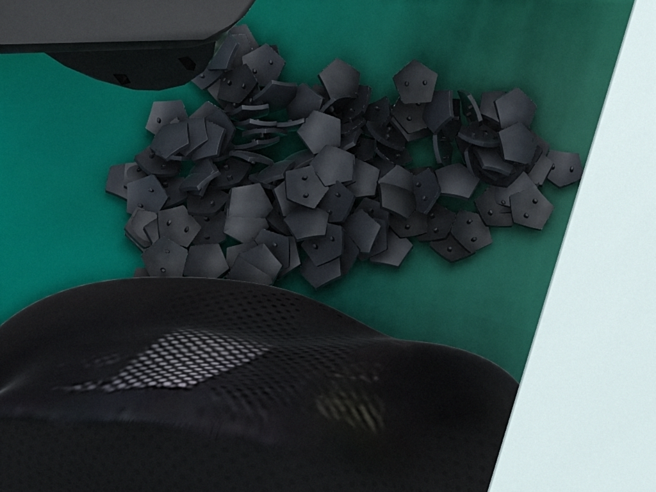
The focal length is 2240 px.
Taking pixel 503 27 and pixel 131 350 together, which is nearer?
pixel 131 350

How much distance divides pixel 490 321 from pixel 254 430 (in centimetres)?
16.5

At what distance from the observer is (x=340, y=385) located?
2.768ft

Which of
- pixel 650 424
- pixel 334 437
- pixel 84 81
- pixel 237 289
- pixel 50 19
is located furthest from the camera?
pixel 84 81

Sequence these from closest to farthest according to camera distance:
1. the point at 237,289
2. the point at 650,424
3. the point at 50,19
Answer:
the point at 650,424, the point at 50,19, the point at 237,289

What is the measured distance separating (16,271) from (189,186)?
0.270 feet

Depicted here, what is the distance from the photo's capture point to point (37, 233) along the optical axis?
3.169 ft

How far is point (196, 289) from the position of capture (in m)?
0.918

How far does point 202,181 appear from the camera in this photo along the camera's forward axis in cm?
96.0

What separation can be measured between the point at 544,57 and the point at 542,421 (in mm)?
614

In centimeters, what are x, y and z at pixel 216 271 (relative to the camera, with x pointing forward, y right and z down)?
(95.0, -4.7, 1.1)

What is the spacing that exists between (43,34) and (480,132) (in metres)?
0.480

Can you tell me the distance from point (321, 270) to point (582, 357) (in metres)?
0.537

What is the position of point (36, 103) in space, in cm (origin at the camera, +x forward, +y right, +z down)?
(99.7, -13.0, -6.3)

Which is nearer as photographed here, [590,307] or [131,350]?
[590,307]

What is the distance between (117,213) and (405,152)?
0.128 metres

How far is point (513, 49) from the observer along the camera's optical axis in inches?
39.79

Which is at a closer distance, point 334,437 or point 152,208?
point 334,437

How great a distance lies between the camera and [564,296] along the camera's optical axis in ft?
1.380

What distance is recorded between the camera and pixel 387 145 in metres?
0.966

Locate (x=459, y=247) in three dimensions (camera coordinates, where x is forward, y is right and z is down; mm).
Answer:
(960, 56, 1)

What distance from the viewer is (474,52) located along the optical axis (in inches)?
39.75

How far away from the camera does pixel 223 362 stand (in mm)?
857
